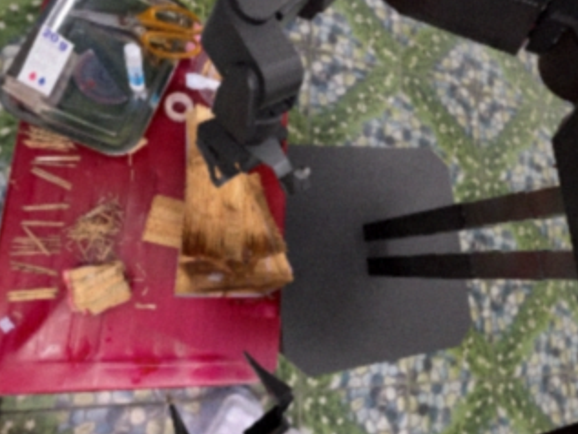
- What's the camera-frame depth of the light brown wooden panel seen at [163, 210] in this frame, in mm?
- Around 576mm.
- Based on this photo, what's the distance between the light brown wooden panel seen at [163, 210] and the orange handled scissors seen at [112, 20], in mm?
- Around 332mm.
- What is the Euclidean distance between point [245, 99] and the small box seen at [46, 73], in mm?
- Around 384mm.
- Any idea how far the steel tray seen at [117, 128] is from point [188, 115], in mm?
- Around 117mm.
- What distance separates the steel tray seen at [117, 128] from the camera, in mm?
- Around 568mm.
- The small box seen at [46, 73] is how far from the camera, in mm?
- Around 518mm.
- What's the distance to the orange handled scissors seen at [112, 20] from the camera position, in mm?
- Around 575mm.
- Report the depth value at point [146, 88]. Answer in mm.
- Around 592mm.
